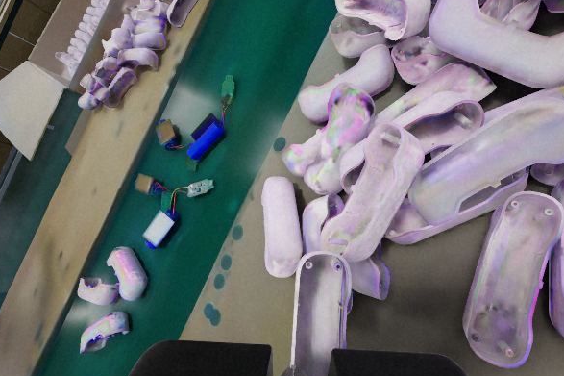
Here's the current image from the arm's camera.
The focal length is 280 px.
Prompt: How should the TCP move, along its own three axes, to reach the shell seen at <524, 234>? A rough figure will do.
Response: Right by 14 centimetres; up by 5 centimetres; forward by 6 centimetres.

